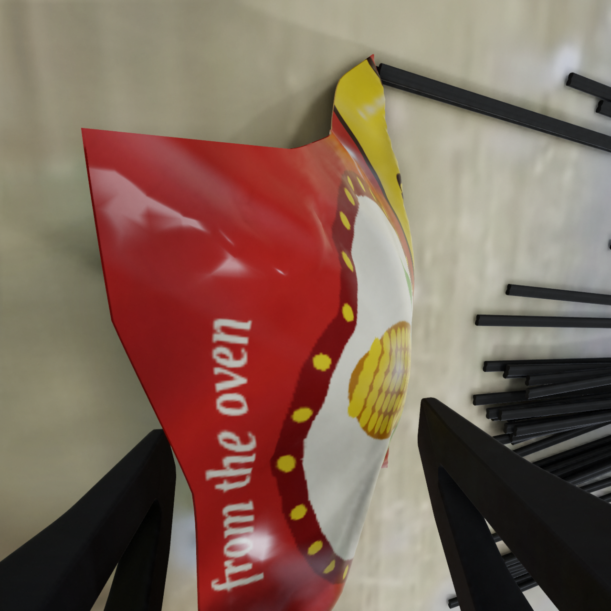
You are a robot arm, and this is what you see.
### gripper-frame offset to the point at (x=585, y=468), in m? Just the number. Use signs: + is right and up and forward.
[0.13, -0.09, 0.07]

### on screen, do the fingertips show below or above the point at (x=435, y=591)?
above

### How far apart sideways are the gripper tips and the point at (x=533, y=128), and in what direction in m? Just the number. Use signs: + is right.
0.09

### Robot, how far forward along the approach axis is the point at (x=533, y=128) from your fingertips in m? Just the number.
0.10

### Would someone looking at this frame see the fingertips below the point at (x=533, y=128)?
yes

